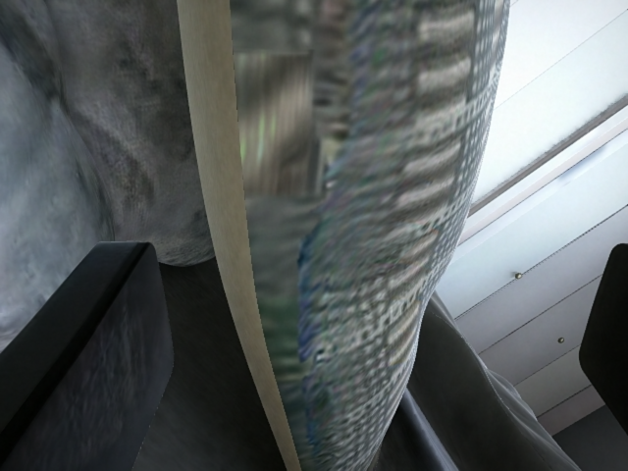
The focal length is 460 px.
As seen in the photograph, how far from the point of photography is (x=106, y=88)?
0.177 m

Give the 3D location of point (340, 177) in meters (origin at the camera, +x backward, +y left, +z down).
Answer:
(-0.132, -0.007, -0.017)

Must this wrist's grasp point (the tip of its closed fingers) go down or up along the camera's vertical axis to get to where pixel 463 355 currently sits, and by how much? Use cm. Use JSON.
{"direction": "down", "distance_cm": 7.7}

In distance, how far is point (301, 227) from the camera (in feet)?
0.455

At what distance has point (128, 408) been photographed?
0.176ft

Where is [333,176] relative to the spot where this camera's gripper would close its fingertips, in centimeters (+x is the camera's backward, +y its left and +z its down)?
(-6.0, 0.4, -2.4)

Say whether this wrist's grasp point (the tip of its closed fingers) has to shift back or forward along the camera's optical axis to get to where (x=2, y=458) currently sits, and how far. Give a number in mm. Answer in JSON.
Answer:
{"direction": "back", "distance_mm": 39}

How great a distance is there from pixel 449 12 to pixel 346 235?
0.225 feet

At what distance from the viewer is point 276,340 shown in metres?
0.156

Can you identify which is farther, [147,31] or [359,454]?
[359,454]

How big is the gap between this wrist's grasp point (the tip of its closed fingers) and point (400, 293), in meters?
0.112

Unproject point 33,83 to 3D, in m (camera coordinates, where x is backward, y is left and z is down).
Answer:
(-0.130, 0.078, -0.042)

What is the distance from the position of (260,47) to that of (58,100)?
0.076 m

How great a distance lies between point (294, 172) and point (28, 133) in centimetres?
7.0

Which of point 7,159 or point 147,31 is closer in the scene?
point 7,159

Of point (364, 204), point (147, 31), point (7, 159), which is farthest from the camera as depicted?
point (147, 31)

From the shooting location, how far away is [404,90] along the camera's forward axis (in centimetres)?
12.3

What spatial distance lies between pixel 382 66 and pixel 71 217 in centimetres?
10.2

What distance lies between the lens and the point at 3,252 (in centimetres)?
11.5

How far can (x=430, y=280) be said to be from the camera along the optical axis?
0.205 meters

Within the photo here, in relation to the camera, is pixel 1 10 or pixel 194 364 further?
pixel 194 364

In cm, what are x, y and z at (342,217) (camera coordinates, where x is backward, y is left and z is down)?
(-14.2, -0.9, -0.6)

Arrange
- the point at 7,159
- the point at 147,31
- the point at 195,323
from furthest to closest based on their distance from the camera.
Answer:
the point at 195,323, the point at 147,31, the point at 7,159

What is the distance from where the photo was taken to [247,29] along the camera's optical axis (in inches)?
4.21

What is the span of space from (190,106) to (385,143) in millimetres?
61

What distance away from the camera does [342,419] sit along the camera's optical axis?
0.603ft

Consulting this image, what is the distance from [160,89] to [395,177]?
0.380 ft
